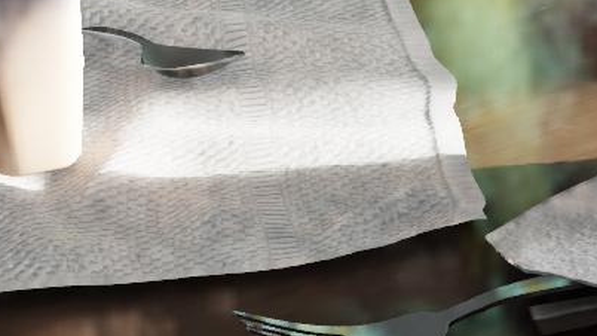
Looking at this photo, what's the depth of pixel [89, 3]?
1073 mm
How far away from the viewer does pixel [444, 106] sit?
990 mm
500 mm: is the jar located at [18, 119] farther than that from the camera?
Yep
What distance is pixel [55, 122] from the camera at?
941 mm
State how much farther from the camera pixel [300, 89] is than pixel [126, 302].
140 mm
Please tell me the depth of the small spoon located at [170, 61] as seen from the camera.
1039 mm
what is distance of pixel [164, 78] to the camera
1031 mm
Find the distance between pixel [444, 106] and the small spoon located at [170, 61].
113 mm
